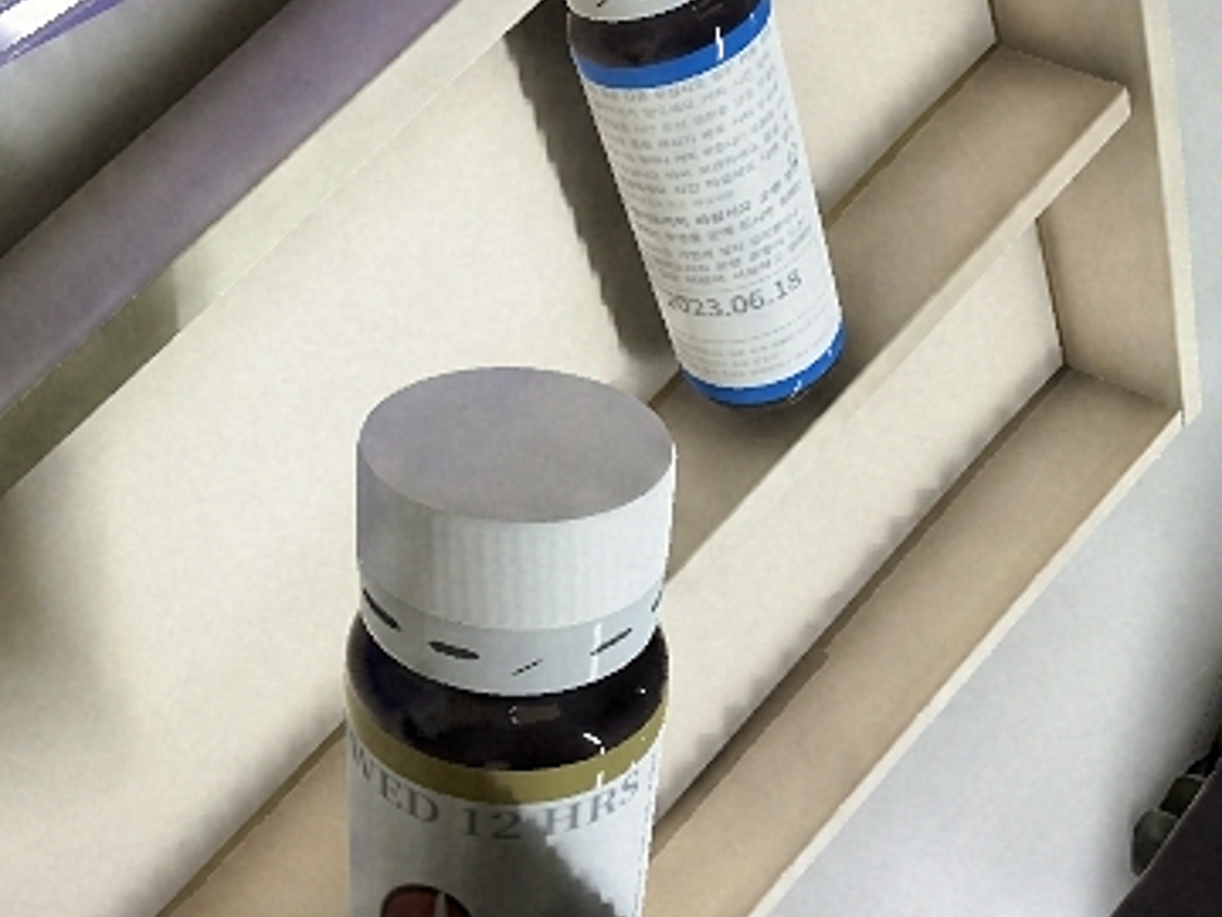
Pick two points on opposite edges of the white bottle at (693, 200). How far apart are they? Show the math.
Actual span ≈ 2.3 cm
Endpoints: (631, 222), (807, 162)
Apparent span = √((807 - 631)² + (222 - 162)²) = 186 px
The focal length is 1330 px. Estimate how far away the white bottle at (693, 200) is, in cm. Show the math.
Distance = focal length · actual span / apparent span = 1330 · 2.3 / 186 = 16.4 cm
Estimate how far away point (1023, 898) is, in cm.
41.0
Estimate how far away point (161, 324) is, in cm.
12.1
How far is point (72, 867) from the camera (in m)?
0.174
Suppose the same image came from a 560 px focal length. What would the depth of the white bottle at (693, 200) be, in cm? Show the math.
Distance = focal length · actual span / apparent span = 560 · 2.3 / 186 = 6.9 cm
